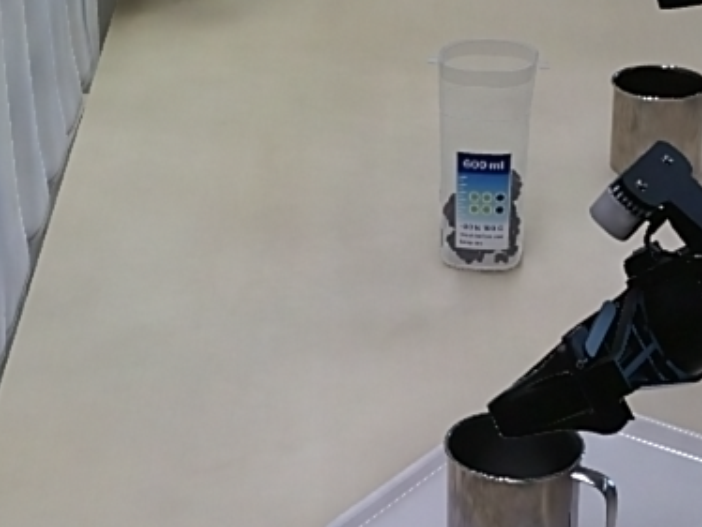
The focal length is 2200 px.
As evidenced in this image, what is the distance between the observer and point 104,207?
1.816m

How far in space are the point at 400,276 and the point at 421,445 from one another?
258 mm

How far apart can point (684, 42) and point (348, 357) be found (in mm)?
744

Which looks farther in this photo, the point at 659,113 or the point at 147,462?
the point at 659,113

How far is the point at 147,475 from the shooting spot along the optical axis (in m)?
1.429

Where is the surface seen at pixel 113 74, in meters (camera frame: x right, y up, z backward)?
(-0.227, 0.182, -2.100)

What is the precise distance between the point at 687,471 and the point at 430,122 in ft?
2.087

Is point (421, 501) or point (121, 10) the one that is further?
point (121, 10)

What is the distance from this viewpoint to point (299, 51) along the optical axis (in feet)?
7.070

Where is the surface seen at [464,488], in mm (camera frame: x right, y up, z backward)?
(66, -132, -1283)

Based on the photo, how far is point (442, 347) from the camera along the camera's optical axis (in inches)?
62.54

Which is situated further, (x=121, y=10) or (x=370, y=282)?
(x=121, y=10)

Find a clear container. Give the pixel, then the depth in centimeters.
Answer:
[498,173], 166.3 centimeters

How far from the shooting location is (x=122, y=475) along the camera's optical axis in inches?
56.25

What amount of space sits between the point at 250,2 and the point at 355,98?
29.8cm

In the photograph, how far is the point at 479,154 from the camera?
65.27 inches

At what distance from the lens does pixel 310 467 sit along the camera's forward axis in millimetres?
1437

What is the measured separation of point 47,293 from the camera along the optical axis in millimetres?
1671
